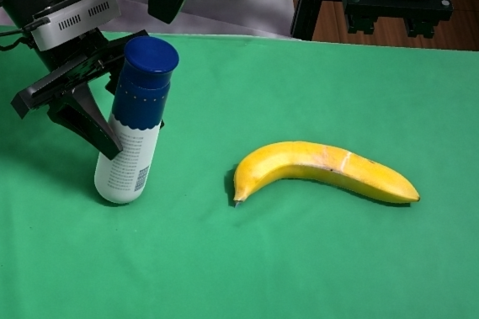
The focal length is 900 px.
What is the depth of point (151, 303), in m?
0.81
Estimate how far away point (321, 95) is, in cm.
99.8
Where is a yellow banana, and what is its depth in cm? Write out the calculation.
Position in the image: (298, 162)
Opposite edges: (234, 175), (393, 170)
Span in pixels = √((393 − 234)² + (175 − 170)²) = 159 px
Physical span ≈ 16.0 cm
Depth = focal length × physical span / span in pixels = 900 × 16.0 / 159 = 90.6 cm
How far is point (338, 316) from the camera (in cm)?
81.5
